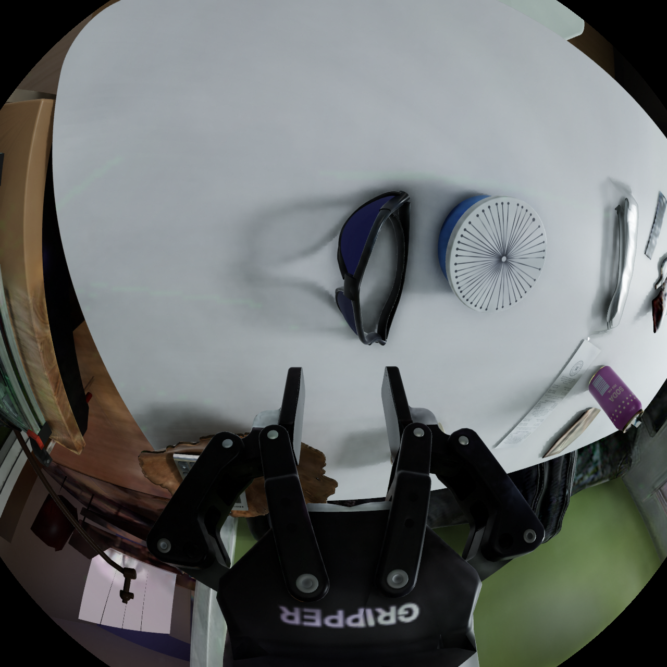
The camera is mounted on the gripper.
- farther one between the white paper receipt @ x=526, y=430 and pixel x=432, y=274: the white paper receipt @ x=526, y=430
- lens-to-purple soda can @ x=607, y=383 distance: 0.309 m
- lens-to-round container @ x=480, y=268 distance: 0.195 m
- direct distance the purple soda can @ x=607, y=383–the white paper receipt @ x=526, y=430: 0.180 m
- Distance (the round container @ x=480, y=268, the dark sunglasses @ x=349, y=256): 0.105 m
